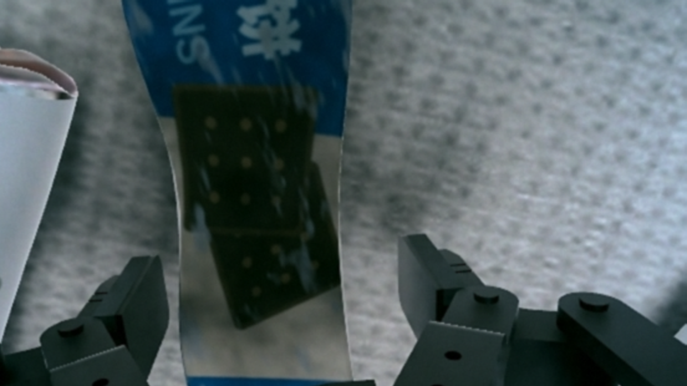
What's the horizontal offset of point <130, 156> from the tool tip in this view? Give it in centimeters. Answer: left by 4.6 centimeters
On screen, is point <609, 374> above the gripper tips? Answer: no
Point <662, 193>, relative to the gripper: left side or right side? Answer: right
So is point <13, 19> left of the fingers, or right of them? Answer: left
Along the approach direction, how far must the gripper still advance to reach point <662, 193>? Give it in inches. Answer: around 1.2 inches
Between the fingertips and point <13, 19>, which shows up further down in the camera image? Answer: the fingertips
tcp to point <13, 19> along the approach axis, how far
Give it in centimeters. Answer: around 2.5 centimeters
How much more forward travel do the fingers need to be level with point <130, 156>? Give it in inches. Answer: around 1.0 inches
